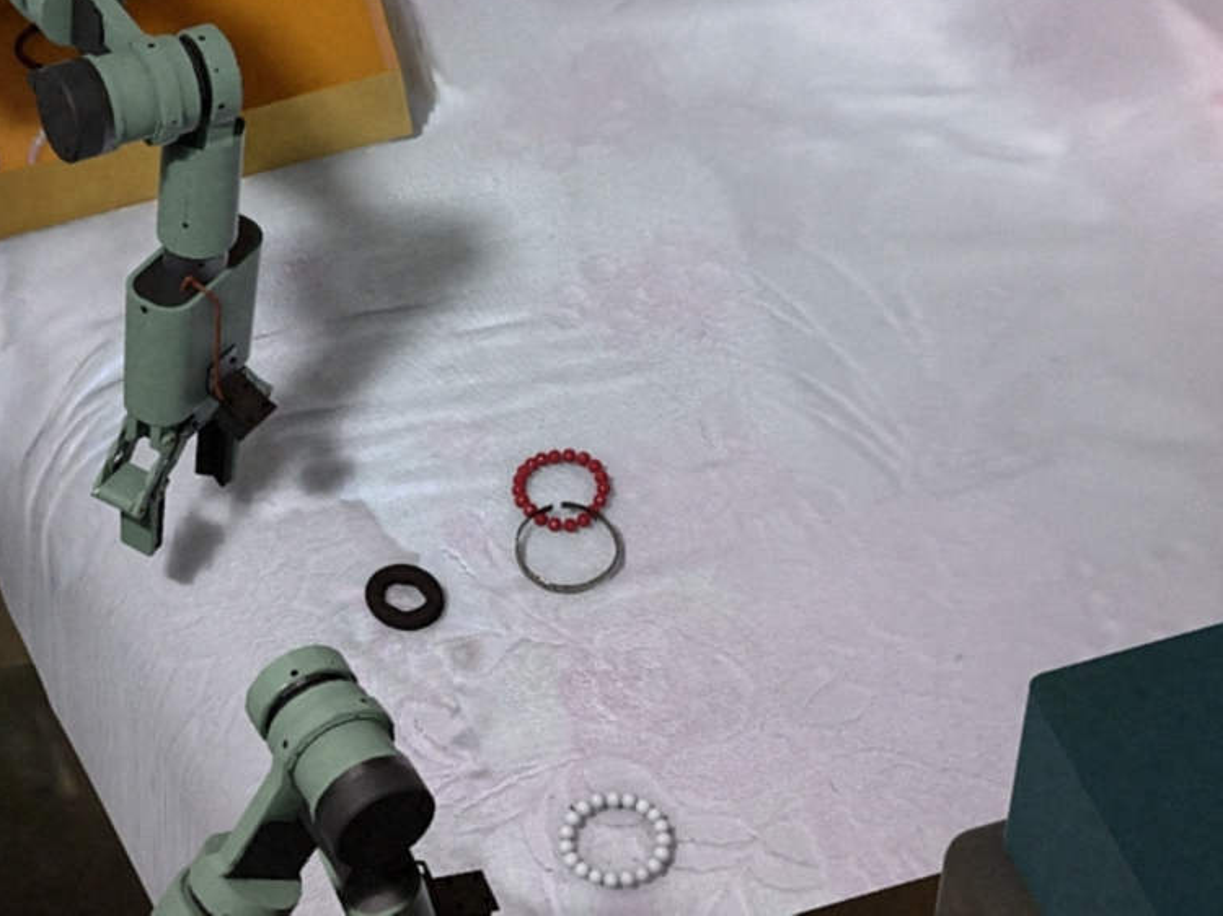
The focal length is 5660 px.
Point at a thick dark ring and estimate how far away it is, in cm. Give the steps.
Position in the image: (377, 592)
Opposite edges: (365, 597), (443, 597)
Size in the image = 443 - 365 = 78 px
True size: about 4.7 cm
Distance from the camera = focal length * true size / size in the image = 5660 * 4.7 / 78 = 341.1 cm
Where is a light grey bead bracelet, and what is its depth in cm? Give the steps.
Position in the image: (628, 801)
Opposite edges: (559, 834), (670, 845)
Size in the image = sqrt((670 - 559)^2 + (845 - 834)^2) = 112 px
True size: about 6.4 cm
Distance from the camera = focal length * true size / size in the image = 5660 * 6.4 / 112 = 323.4 cm
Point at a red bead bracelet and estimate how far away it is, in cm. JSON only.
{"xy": [522, 476], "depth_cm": 344.2}
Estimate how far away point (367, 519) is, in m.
3.433
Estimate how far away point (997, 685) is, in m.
3.352
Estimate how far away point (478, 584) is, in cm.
339.6
